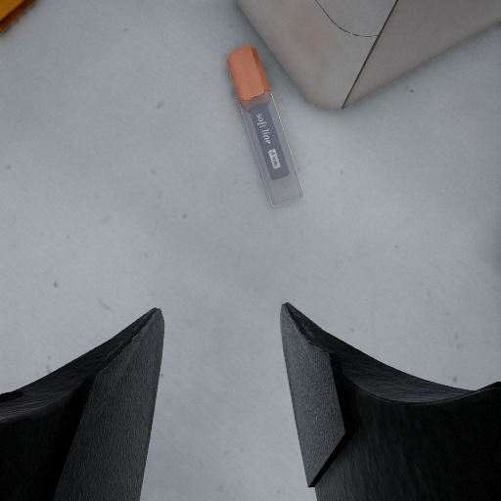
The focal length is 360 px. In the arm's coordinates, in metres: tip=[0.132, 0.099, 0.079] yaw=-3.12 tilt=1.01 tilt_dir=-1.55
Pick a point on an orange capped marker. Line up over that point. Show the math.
Orange capped marker: at (269, 123)
Going straight down, the gripper lands at: (227, 304)
Gap right in the image ≈ 0.035 m
Gap up in the image ≈ 0.125 m
Image right, in the arm's axes = (cos(yaw), sin(yaw)) = (cos(-3.12), sin(-3.12)) = (-1.000, -0.022)
Image up, in the arm's axes = (-sin(yaw), cos(yaw)) = (0.022, -1.000)
Move = gap right × image right + gap up × image up = 0.035 × (-1.000, -0.022) + 0.125 × (0.022, -1.000) = (-0.032, -0.126) m
New position = tip + move = (0.132, 0.099) + (-0.032, -0.126) = (0.100, -0.027) m
Length of the move = √((-0.032)² + (-0.126)²) = 0.130 m
Lined up before the move (within 0.02 m)? 0.130 ≥ 0.02, so no
